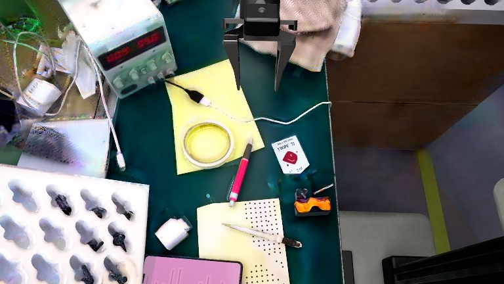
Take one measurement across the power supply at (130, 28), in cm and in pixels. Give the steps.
Actual size ~ 13.3 cm
Edge pixels: (90, 53), (159, 11)
Size in pixels = sqrt((159 - 90)**2 + (53 - 11)**2) = 81 px
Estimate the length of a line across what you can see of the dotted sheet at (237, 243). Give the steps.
Actual size ~ 12.8 cm
Edge pixels: (199, 247), (275, 241)
Size in pixels = sqrt((275 - 199)**2 + (247 - 241)**2) = 76 px
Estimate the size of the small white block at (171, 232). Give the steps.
Actual size ~ 5.4 cm
Edge pixels: (161, 241), (188, 220)
Size in pixels = sqrt((188 - 161)**2 + (241 - 220)**2) = 34 px
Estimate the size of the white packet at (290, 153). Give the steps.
Actual size ~ 7.2 cm
Edge pixels: (284, 139), (298, 173)
Size in pixels = sqrt((298 - 284)**2 + (173 - 139)**2) = 37 px
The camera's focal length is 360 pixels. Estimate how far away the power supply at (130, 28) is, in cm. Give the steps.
Distance = focal length * actual size / size in pixels = 360 * 13.3 / 81 = 59.1 cm
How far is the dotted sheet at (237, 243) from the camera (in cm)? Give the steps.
Distance = focal length * actual size / size in pixels = 360 * 12.8 / 76 = 60.6 cm
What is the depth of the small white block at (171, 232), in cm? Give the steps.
Distance = focal length * actual size / size in pixels = 360 * 5.4 / 34 = 57.2 cm
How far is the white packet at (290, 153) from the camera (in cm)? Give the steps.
Distance = focal length * actual size / size in pixels = 360 * 7.2 / 37 = 70.1 cm
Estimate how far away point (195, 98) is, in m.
0.70
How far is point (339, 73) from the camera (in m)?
0.95
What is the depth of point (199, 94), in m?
0.71
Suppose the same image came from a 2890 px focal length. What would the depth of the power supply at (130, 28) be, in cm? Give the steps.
Distance = focal length * actual size / size in pixels = 2890 * 13.3 / 81 = 474.5 cm
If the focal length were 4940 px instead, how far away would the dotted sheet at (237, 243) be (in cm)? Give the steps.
Distance = focal length * actual size / size in pixels = 4940 * 12.8 / 76 = 832.0 cm
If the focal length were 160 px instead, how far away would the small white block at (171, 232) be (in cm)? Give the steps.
Distance = focal length * actual size / size in pixels = 160 * 5.4 / 34 = 25.4 cm
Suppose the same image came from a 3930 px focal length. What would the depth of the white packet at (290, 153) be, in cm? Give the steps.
Distance = focal length * actual size / size in pixels = 3930 * 7.2 / 37 = 764.8 cm
